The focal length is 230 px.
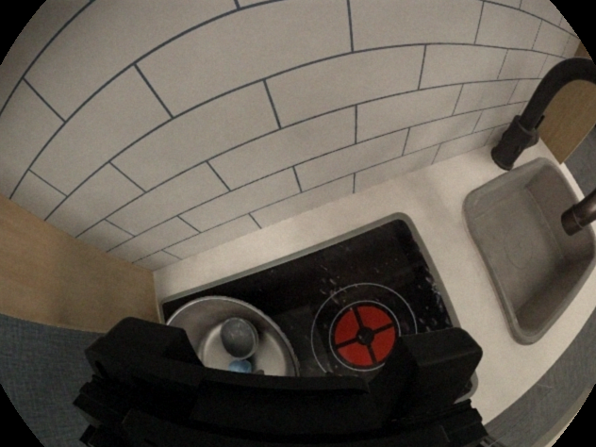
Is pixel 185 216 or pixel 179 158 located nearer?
pixel 179 158

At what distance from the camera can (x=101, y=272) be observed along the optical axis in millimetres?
155

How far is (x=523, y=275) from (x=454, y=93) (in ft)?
0.86

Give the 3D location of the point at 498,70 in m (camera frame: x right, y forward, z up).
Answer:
(0.171, 0.114, 0.131)

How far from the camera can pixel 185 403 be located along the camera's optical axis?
3.3 cm

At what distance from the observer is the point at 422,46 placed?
0.10m

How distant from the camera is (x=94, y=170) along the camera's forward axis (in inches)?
3.90

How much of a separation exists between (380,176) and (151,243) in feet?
0.75

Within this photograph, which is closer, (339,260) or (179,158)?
(179,158)

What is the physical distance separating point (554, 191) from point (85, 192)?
537 millimetres

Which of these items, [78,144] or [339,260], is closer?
[78,144]

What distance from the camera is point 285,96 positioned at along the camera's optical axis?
0.11 m

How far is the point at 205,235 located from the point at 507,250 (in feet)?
1.23

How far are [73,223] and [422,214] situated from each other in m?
0.31

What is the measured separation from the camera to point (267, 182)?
17.2cm

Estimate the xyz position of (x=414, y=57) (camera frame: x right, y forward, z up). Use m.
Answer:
(0.070, 0.102, 0.100)

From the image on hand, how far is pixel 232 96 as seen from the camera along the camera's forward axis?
0.10 meters

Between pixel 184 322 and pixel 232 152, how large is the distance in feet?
0.47

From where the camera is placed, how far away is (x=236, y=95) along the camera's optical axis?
0.333ft

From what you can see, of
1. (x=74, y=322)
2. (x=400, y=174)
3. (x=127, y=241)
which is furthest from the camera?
(x=400, y=174)

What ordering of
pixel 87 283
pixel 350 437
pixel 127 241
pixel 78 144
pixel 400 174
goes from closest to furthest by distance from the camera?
pixel 350 437 → pixel 78 144 → pixel 87 283 → pixel 127 241 → pixel 400 174

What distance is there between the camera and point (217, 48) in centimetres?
7.6

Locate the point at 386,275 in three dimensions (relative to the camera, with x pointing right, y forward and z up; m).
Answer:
(0.076, 0.187, -0.045)
